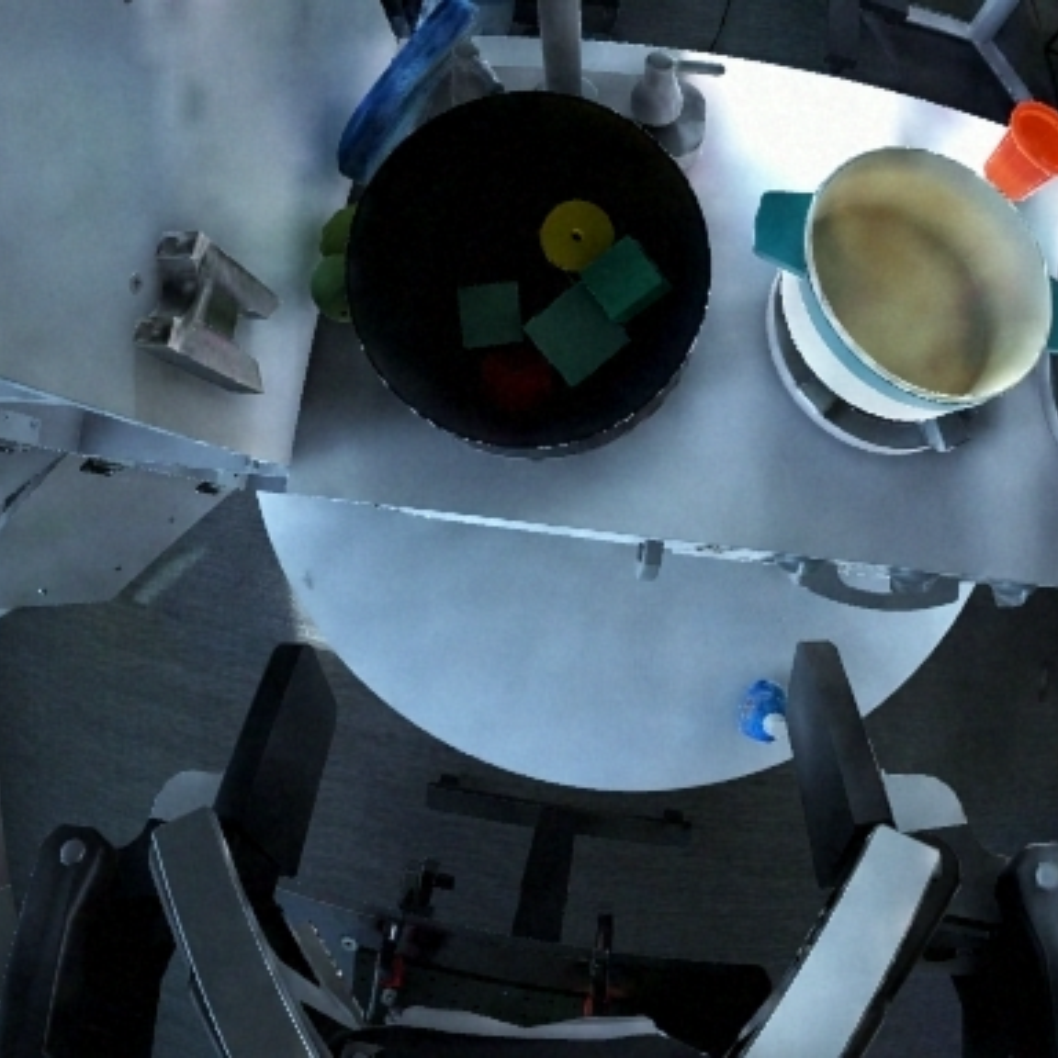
Measured across, the dark green block at 568,345 comes to 3.7 cm.
Measured point to point, the cream pot at 899,271 and the yellow toy at 557,219 are 17.7 cm apart.
